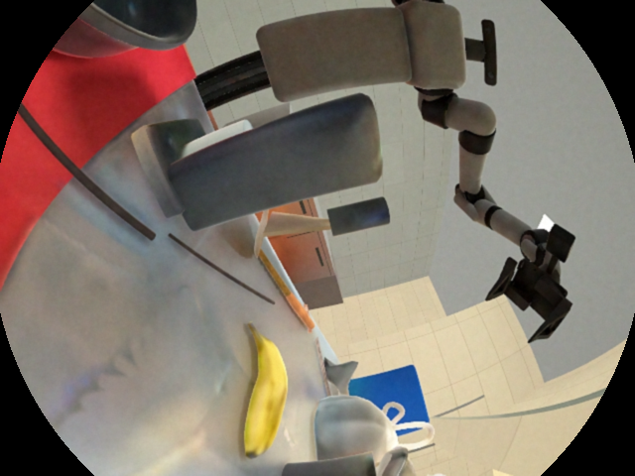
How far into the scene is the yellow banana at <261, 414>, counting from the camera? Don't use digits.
one hundred seventy millimetres

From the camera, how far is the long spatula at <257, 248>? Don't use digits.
two hundred ninety-seven millimetres

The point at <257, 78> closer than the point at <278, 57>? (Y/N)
N

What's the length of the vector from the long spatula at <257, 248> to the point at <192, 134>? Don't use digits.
one hundred sixty-nine millimetres

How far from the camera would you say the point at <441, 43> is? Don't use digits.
two hundred sixty-two millimetres

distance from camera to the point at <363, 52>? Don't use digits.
three hundred seven millimetres

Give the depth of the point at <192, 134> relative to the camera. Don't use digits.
one hundred eighty-two millimetres

